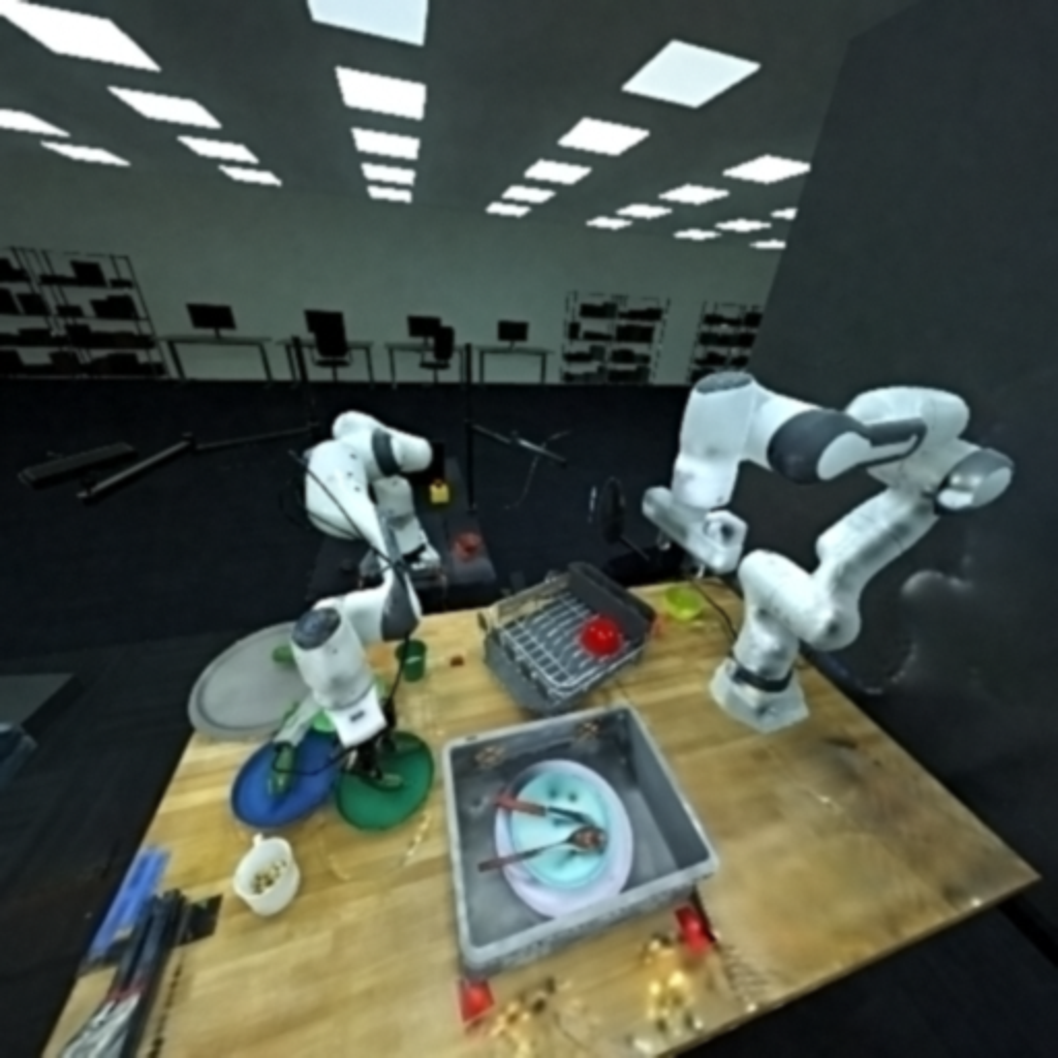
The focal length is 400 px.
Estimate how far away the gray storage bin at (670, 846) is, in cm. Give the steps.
Physical span ≈ 39.4 cm
Edges: (452, 866), (673, 776)
Apparent span = √((673 - 452)² + (866 - 776)²) = 239 px
Distance = focal length × physical span / apparent span = 400 × 39.4 / 239 = 65.9 cm
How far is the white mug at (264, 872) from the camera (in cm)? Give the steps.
Physical span ≈ 9.4 cm
Edges: (242, 859), (295, 890)
Apparent span = √((295 - 242)² + (890 - 859)²) = 61 px
Distance = focal length × physical span / apparent span = 400 × 9.4 / 61 = 61.6 cm
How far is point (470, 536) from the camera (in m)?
1.459
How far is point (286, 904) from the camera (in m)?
0.612
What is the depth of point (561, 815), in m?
0.727
